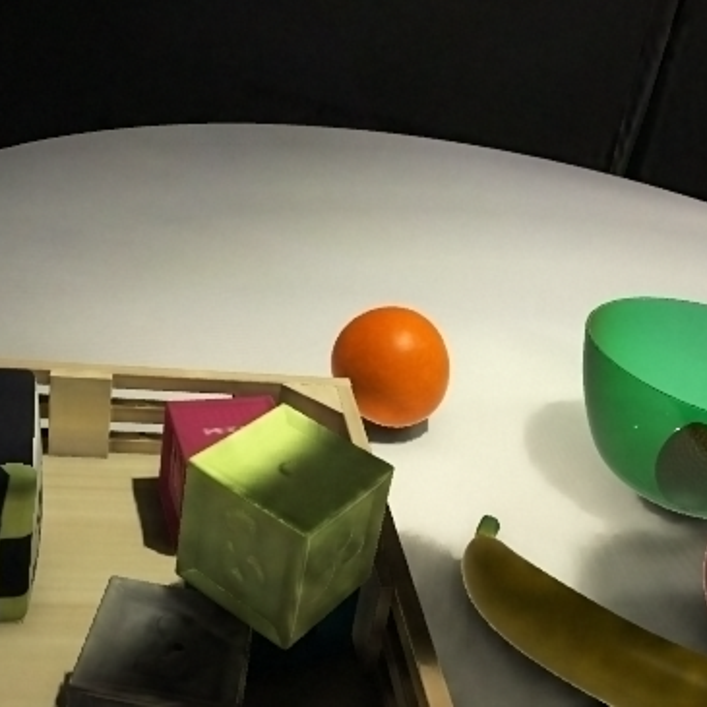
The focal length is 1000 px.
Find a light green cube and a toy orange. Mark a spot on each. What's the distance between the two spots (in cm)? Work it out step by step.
Light green cube: at (289, 523), depth ≈ 32.6 cm
Toy orange: at (388, 394), depth ≈ 56.4 cm
Gap across the image ≈ 5.5 cm
Depth gap = 56.4 - 32.6 = 23.8 cm
Total distance = sqrt(gap across the image^2 + depth gap^2) = sqrt(5.5^2 + 23.8^2) = 24.4 cm
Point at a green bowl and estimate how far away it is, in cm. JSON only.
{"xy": [665, 363], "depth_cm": 63.5}
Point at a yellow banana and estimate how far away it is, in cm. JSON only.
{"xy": [659, 667], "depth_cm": 40.4}
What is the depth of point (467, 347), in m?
0.715
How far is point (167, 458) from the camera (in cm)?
49.2
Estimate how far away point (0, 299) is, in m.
0.679
